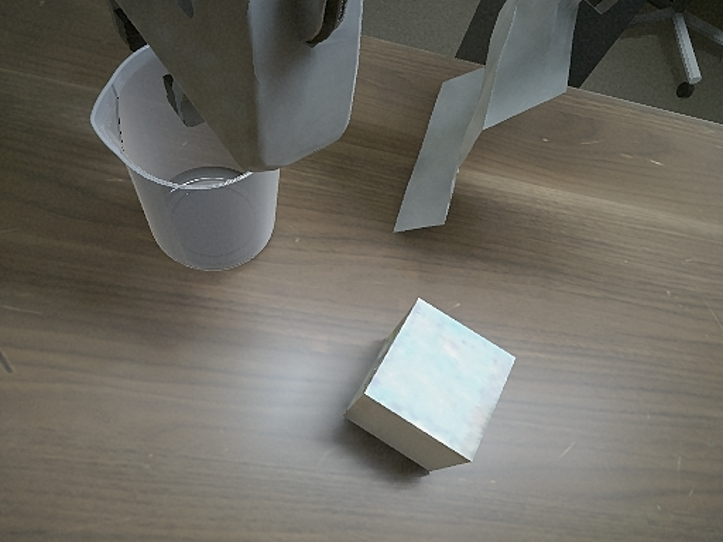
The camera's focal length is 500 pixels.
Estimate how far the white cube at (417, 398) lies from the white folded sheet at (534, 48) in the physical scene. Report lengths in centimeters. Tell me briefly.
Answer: ~15.8 cm
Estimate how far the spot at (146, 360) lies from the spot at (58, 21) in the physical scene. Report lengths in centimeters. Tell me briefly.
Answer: ~24.1 cm
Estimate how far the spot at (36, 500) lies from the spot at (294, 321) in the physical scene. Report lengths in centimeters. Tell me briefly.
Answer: ~13.8 cm
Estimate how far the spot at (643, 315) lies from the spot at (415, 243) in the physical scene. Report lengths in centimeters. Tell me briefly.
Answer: ~15.4 cm
